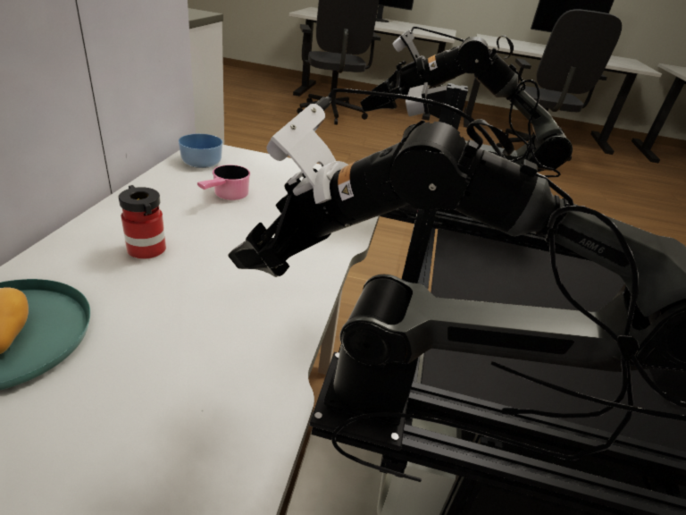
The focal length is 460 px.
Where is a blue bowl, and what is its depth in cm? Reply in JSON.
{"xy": [196, 145], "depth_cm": 126.6}
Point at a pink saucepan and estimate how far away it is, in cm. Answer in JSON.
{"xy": [238, 188], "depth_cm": 107.0}
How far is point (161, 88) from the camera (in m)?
1.16
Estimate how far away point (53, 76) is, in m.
0.83
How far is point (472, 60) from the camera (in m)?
0.89
